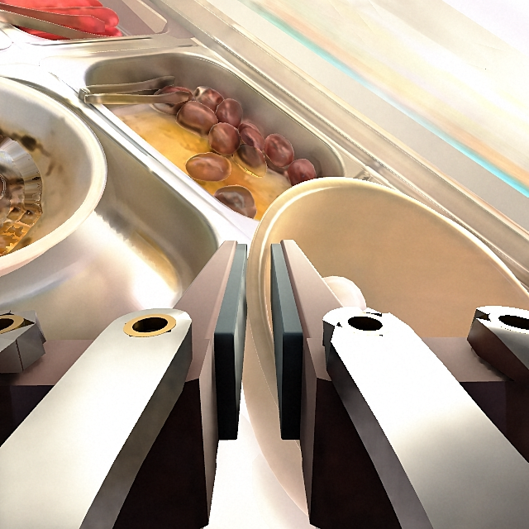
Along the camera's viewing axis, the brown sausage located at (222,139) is 47.4 centimeters out.
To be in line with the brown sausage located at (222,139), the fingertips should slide 5.0 centimeters left.
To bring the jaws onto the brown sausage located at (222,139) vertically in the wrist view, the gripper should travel 6.1 centimeters up.
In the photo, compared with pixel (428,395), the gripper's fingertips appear higher.
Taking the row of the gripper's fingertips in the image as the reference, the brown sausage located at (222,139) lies above it.
